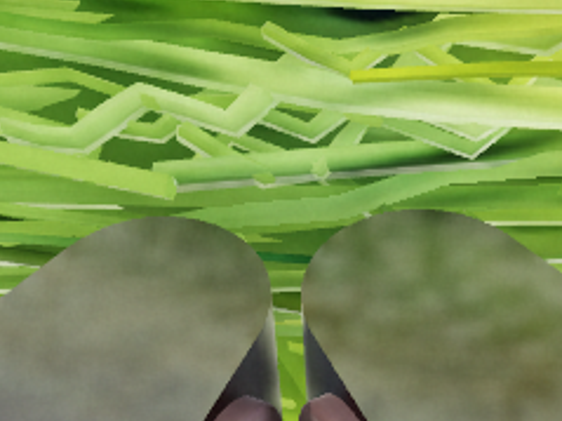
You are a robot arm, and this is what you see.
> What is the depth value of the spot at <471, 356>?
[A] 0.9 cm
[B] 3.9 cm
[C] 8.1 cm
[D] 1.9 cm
C
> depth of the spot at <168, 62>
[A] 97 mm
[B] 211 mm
A
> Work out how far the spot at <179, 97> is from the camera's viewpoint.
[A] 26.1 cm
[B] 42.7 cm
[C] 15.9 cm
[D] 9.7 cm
D
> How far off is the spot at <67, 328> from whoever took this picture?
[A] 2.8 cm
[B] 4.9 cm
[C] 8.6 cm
C
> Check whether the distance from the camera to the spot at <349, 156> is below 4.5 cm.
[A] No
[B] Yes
A
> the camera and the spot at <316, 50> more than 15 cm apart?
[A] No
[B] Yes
A
